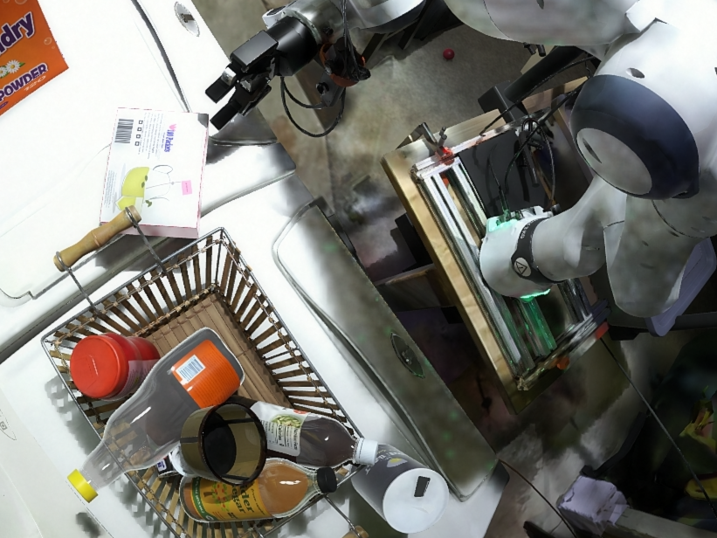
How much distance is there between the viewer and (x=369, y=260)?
1.614m

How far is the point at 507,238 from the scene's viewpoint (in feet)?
2.550

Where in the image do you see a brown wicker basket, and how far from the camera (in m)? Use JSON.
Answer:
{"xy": [252, 358], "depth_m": 0.565}

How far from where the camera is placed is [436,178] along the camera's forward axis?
84.5 cm

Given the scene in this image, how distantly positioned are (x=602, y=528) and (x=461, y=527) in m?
1.347

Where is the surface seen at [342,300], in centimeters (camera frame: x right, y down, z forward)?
(-2.3, 4.7, 65.9)

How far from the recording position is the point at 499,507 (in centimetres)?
163.7

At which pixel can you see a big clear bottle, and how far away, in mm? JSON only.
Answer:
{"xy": [153, 411], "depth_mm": 420}

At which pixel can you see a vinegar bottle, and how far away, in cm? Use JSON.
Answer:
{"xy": [224, 502], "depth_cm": 43.8}

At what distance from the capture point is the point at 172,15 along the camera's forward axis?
63.6 cm

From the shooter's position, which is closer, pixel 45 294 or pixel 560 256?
pixel 45 294

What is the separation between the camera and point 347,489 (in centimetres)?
58.6

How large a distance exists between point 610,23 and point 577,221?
403 mm

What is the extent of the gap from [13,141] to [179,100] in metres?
0.264

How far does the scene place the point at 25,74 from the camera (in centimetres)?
46.7

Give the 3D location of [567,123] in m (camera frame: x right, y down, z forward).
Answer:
(0.429, -0.297, 0.817)

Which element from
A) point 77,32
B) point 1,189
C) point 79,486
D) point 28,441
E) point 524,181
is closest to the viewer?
point 79,486

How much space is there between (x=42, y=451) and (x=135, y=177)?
1.277 feet

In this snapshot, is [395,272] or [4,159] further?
[395,272]

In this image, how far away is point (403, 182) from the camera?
86.1 cm
